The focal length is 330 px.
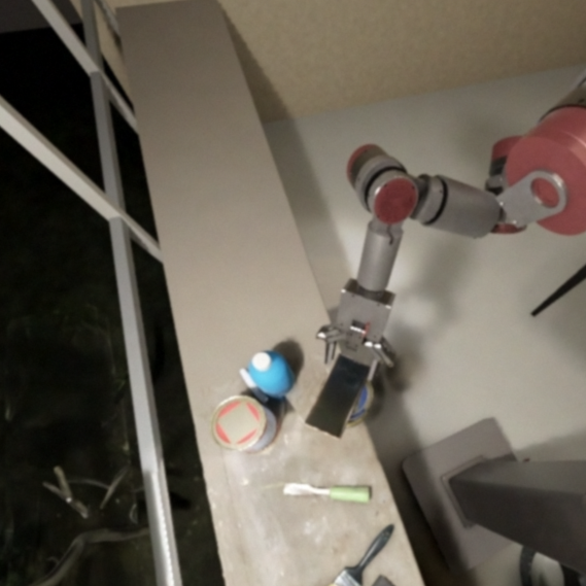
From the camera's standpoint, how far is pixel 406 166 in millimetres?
1855

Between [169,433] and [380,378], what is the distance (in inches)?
37.92

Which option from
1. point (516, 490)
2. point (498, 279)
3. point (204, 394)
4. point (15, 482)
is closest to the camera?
point (516, 490)

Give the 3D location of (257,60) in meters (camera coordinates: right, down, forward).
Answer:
(-0.096, -1.066, 1.888)

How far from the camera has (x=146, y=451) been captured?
659 millimetres

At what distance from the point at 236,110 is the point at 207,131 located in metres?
0.132

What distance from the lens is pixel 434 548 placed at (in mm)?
937

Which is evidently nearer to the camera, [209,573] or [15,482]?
[209,573]

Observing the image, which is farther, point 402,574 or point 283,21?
point 283,21

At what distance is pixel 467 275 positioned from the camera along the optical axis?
1.462 m

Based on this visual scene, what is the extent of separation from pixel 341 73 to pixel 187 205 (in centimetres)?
136.5

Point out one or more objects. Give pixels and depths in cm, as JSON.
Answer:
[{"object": "blue bottle", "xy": [284, 382], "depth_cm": 72.3}, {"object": "black phone", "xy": [343, 387], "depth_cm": 63.3}]

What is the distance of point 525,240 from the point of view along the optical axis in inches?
59.30

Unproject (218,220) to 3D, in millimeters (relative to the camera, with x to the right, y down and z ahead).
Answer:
(-182, -184, 1099)

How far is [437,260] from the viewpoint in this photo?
1.531 meters

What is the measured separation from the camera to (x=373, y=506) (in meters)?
0.630

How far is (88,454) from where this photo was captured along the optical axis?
5.038 ft

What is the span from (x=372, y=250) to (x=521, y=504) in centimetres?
63.1
